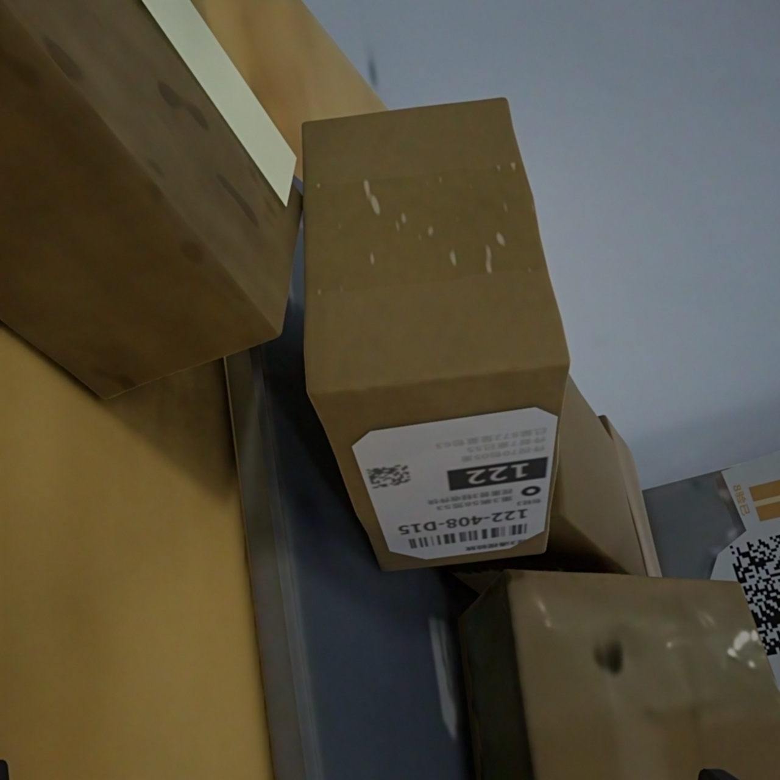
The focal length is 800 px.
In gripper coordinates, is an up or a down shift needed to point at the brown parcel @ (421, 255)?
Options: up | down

up

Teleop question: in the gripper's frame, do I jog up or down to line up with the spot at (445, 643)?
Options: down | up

down

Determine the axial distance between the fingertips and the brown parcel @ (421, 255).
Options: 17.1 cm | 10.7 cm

17.1 cm

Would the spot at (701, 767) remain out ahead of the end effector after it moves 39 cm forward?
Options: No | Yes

No

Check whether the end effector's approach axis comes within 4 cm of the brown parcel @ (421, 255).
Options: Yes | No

No

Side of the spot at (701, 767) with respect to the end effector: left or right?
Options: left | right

right

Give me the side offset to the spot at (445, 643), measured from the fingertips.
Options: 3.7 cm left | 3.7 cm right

3.7 cm right

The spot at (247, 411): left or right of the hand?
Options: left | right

left

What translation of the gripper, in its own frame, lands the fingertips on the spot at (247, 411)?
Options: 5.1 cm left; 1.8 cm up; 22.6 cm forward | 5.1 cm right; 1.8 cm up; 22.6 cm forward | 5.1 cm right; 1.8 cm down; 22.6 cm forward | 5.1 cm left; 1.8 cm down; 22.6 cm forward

5.1 cm left; 1.8 cm down; 22.6 cm forward

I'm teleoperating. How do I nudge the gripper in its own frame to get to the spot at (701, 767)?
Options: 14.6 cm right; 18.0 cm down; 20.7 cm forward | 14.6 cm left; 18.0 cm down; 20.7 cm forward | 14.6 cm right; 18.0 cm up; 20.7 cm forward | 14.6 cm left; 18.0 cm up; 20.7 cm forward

14.6 cm right; 18.0 cm down; 20.7 cm forward

